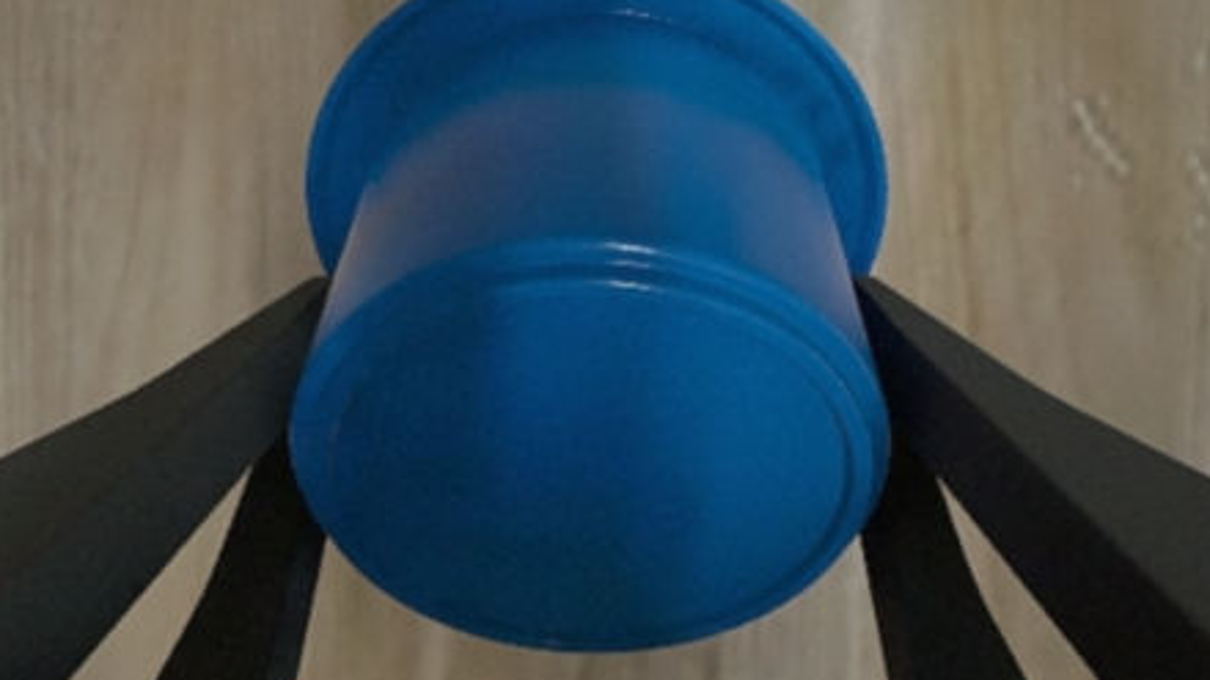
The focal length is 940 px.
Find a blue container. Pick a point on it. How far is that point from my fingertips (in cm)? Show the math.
Where the fingertips would meet: at (594, 316), depth ≈ 11.3 cm
Blue container: at (620, 221), depth ≈ 7.8 cm
Forward = object depth - fingertip depth = 7.8 - 11.3 = -3.5 cm
Right of the fingertips ≈ 0.3 cm
Down from the fingertips ≈ -1.1 cm
Straight-line distance = sqrt(forward^2 + right^2 + down^2) = sqrt((-3.5)^2 + 0.3^2 + (-1.1)^2) = 3.7 cm
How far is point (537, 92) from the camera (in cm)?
9.6
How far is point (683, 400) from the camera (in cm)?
8.5
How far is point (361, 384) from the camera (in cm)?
8.4
